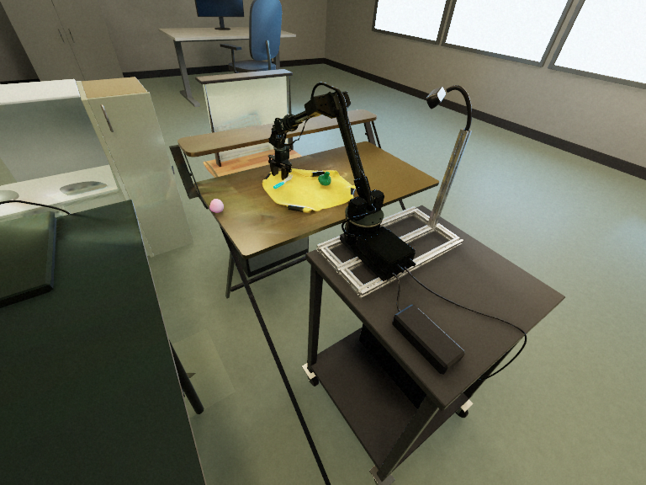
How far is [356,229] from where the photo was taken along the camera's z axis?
76.5 centimetres

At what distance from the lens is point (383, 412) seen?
1067 millimetres

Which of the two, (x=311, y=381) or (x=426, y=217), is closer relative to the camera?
(x=426, y=217)

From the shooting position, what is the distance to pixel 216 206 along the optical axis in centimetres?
91.5

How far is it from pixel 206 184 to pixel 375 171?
63.7 cm

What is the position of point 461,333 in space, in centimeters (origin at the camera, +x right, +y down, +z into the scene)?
(30.0, 19.6, 65.9)

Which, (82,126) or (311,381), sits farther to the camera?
(82,126)

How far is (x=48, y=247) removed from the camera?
0.87 metres

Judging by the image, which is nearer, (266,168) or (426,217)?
(426,217)

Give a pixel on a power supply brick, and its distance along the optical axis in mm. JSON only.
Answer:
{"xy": [420, 334], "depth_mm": 610}

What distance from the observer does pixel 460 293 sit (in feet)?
2.44

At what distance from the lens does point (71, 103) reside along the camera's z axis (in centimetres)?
142.9

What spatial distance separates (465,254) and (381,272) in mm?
297

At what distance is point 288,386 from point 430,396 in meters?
0.57

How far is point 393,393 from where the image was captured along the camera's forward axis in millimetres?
1117

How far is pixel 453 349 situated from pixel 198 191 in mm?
896

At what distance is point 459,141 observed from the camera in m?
0.75

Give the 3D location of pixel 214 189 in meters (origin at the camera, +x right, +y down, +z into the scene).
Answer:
(-0.373, -0.180, 1.041)
